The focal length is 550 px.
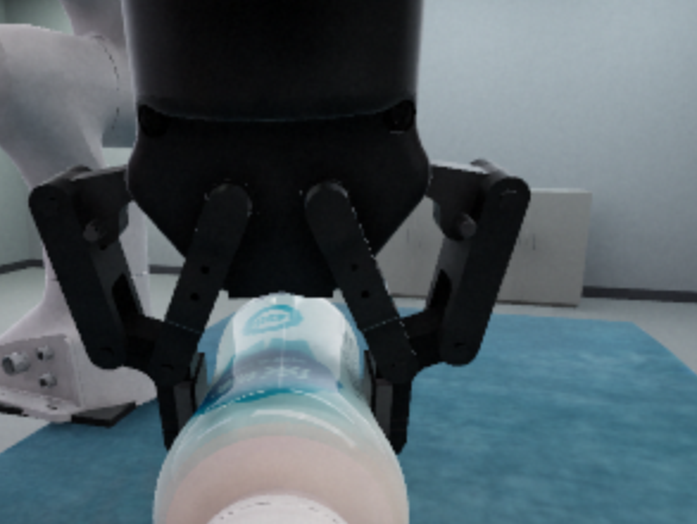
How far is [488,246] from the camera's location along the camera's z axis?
159 millimetres

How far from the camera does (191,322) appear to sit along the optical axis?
154mm

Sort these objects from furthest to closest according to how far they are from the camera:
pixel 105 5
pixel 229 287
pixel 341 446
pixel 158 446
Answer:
pixel 105 5, pixel 158 446, pixel 229 287, pixel 341 446

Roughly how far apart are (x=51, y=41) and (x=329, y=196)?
0.475 metres

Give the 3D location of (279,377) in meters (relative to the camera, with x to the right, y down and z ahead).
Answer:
(-0.020, 0.032, 0.148)

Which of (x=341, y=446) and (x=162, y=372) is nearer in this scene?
(x=341, y=446)

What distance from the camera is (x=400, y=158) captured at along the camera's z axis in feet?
0.488

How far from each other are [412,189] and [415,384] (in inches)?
22.04

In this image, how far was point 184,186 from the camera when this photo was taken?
0.145 metres

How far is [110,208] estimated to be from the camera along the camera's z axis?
152 millimetres

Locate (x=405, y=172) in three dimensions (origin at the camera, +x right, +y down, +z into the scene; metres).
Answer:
(0.014, -0.023, 0.150)

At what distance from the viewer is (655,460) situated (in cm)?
52.4

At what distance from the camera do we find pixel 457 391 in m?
0.665

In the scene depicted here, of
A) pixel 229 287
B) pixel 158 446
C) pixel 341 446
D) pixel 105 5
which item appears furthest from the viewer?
pixel 105 5

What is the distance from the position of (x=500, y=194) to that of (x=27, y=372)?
589 mm

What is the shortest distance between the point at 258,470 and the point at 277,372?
0.116 feet

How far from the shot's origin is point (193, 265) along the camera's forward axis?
147mm

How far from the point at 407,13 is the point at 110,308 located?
0.366ft

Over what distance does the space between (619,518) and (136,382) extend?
465 mm

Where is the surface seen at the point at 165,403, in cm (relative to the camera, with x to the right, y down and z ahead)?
(-6.2, 4.8, 17.5)

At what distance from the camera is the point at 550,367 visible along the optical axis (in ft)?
2.488

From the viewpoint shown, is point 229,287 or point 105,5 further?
point 105,5
